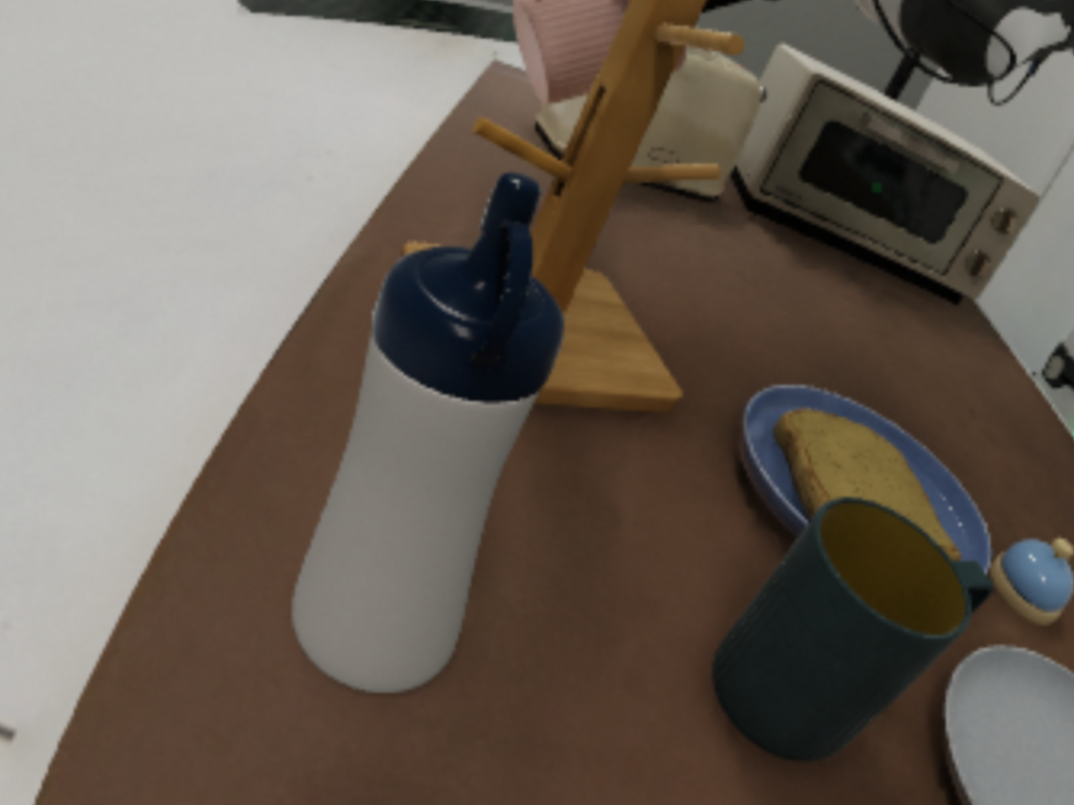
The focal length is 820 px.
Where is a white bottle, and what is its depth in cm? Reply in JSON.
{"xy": [389, 575], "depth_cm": 26.0}
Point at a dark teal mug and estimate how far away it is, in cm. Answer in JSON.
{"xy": [771, 678], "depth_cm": 33.6}
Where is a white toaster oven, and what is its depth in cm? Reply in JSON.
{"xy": [870, 168], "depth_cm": 96.0}
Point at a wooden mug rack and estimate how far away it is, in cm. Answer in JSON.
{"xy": [607, 370], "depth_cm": 52.4}
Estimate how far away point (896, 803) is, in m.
0.36
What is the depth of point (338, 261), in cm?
52.0
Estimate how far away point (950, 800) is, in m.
0.37
